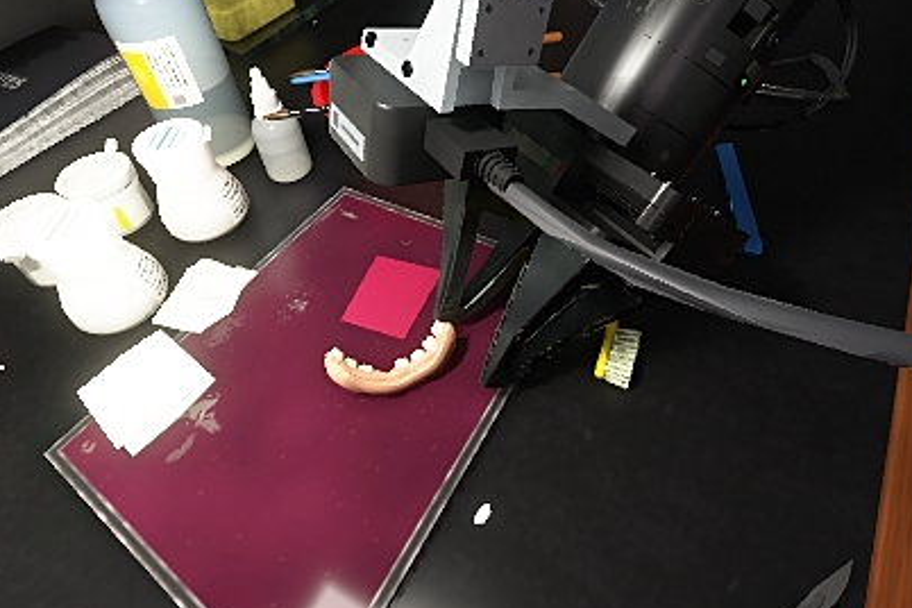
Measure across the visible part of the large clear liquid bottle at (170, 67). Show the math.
True size: about 5.6 cm
Edges: (136, 84), (220, 43)
Apparent size = sqrt((220 - 136)^2 + (84 - 43)^2) = 93 px
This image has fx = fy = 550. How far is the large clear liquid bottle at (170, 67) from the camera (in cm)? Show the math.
Depth = focal length * true size / apparent size = 550 * 5.6 / 93 = 33.1 cm
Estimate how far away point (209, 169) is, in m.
0.311
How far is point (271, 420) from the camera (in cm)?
23.7
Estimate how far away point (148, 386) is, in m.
0.246
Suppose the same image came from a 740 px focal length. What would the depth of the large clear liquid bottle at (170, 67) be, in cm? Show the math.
Depth = focal length * true size / apparent size = 740 * 5.6 / 93 = 44.6 cm
